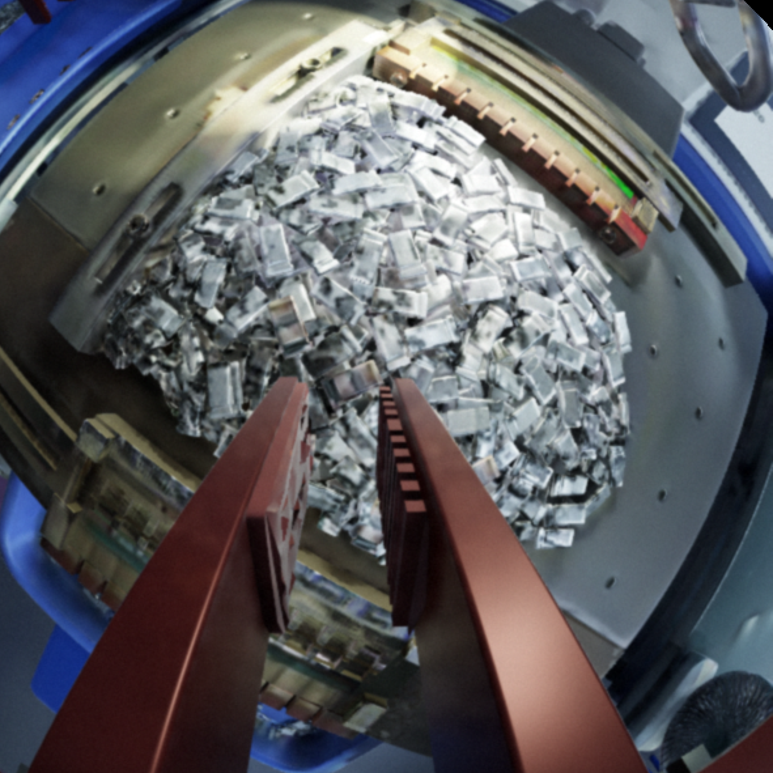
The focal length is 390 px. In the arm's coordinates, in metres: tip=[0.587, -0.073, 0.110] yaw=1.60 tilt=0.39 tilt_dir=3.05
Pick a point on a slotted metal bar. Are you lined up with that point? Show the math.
Slotted metal bar: at (700, 228)
Where the gripper would land: (340, 424)
Error right in the picture ≈ 0.194 m
Error up in the picture ≈ 0.105 m
Picture right, in the arm's axes = (cos(yaw), sin(yaw)) = (cos(1.60), sin(1.60)) = (-0.029, 1.000)
Picture up, in the arm's axes = (-sin(yaw), cos(yaw)) = (-1.000, -0.029)
Move = error right * picture right + error up * picture up = 0.194 * (-0.029, 1.000) + 0.105 * (-1.000, -0.029) = (-0.111, 0.191) m
New position = tip + move = (0.587, -0.073) + (-0.111, 0.191) = (0.476, 0.118) m
Distance to move = sqrt((-0.111)^2 + 0.191^2) = 0.221 m
Lined up (within 0.02 m)? 0.221 >= 0.02, so no
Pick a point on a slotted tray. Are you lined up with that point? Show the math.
Slotted tray: at (115, 475)
Where the gripper would land: (340, 424)
Error right in the picture ≈ -0.077 m
Error up in the picture ≈ -0.019 m
Picture right, in the arm's axes = (cos(yaw), sin(yaw)) = (cos(1.60), sin(1.60)) = (-0.029, 1.000)
Picture up, in the arm's axes = (-sin(yaw), cos(yaw)) = (-1.000, -0.029)
Move = error right * picture right + error up * picture up = -0.077 * (-0.029, 1.000) + (-0.019) * (-1.000, -0.029) = (0.021, -0.076) m
New position = tip + move = (0.587, -0.073) + (0.021, -0.076) = (0.608, -0.149) m
Distance to move = sqrt(0.021^2 + (-0.076)^2) = 0.079 m
Lined up (within 0.02 m)? 0.079 >= 0.02, so no
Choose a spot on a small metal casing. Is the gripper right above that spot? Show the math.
Small metal casing: at (288, 339)
Where the gripper would land: (340, 424)
Error right in the picture ≈ -0.015 m
Error up in the picture ≈ 0.024 m
Picture right, in the arm's axes = (cos(yaw), sin(yaw)) = (cos(1.60), sin(1.60)) = (-0.029, 1.000)
Picture up, in the arm's axes = (-sin(yaw), cos(yaw)) = (-1.000, -0.029)
Move = error right * picture right + error up * picture up = -0.015 * (-0.029, 1.000) + 0.024 * (-1.000, -0.029) = (-0.024, -0.016) m
New position = tip + move = (0.587, -0.073) + (-0.024, -0.016) = (0.563, -0.089) m
Distance to move = sqrt((-0.024)^2 + (-0.016)^2) = 0.029 m
Lined up (within 0.02 m)? 0.029 >= 0.02, so no
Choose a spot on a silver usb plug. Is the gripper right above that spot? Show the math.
Silver usb plug: at (406, 308)
Where the gripper would land: (340, 424)
Error right in the picture ≈ 0.019 m
Error up in the picture ≈ 0.035 m
Picture right, in the arm's axes = (cos(yaw), sin(yaw)) = (cos(1.60), sin(1.60)) = (-0.029, 1.000)
Picture up, in the arm's axes = (-sin(yaw), cos(yaw)) = (-1.000, -0.029)
Move = error right * picture right + error up * picture up = 0.019 * (-0.029, 1.000) + 0.035 * (-1.000, -0.029) = (-0.036, 0.018) m
New position = tip + move = (0.587, -0.073) + (-0.036, 0.018) = (0.551, -0.055) m
Distance to move = sqrt((-0.036)^2 + 0.018^2) = 0.040 m
Lined up (within 0.02 m)? 0.040 >= 0.02, so no
